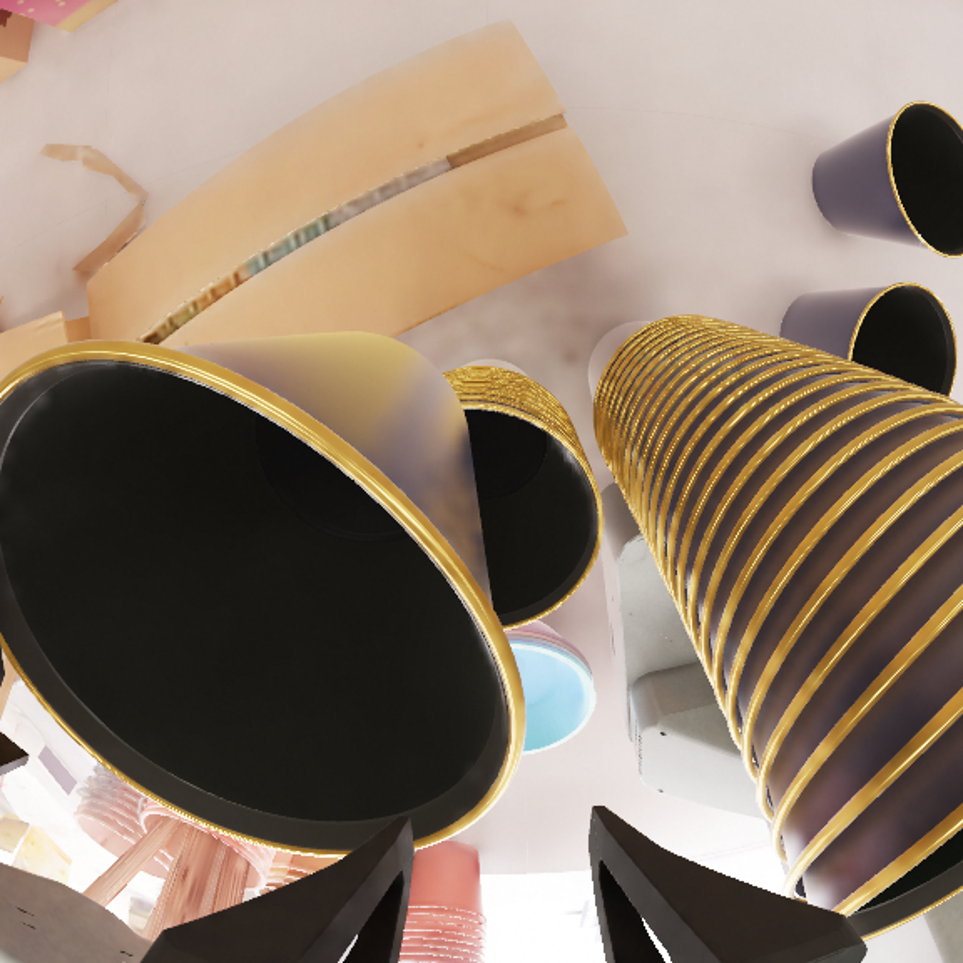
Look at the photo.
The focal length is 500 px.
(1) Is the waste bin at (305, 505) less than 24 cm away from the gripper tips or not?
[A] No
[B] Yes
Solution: A
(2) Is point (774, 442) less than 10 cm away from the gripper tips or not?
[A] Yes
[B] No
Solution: B
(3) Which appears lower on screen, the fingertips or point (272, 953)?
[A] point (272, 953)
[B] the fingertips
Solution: A
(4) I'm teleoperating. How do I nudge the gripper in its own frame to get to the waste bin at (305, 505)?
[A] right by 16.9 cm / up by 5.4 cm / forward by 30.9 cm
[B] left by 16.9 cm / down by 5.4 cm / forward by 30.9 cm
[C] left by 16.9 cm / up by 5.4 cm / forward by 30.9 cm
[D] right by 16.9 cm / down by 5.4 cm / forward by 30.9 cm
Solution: C
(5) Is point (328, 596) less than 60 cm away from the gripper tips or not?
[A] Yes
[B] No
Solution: A
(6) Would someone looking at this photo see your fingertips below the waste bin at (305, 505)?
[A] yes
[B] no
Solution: A
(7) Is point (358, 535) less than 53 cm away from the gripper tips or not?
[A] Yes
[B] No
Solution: A
